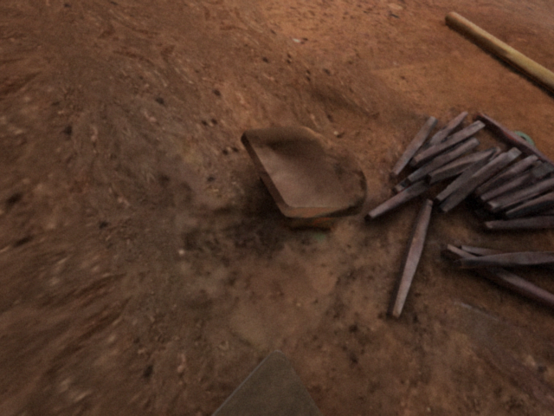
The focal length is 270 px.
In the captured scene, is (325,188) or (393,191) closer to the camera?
(325,188)

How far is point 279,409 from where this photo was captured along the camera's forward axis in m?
0.192

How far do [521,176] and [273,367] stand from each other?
54.0cm

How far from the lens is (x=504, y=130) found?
541 mm

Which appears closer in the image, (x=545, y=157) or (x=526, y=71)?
(x=545, y=157)

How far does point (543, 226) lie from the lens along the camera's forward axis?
0.437 m

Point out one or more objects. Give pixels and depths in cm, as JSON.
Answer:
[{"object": "rock", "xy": [298, 165], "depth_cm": 34.3}, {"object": "tapered bar", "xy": [550, 300], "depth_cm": 37.9}]

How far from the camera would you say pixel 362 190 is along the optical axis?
13.45 inches

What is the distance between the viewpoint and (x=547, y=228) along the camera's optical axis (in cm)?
44.8

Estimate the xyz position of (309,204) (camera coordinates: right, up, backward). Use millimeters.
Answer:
(40, 5, -320)

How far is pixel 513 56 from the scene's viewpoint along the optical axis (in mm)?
686

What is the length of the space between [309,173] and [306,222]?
8.1 cm

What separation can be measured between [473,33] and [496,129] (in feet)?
1.347

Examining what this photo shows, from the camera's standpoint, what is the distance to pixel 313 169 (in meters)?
0.343

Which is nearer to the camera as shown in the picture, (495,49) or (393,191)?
(393,191)

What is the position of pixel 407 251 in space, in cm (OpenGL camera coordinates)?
(19.5, -6.4, -39.0)

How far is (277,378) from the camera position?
20.2cm

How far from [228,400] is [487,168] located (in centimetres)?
52.9
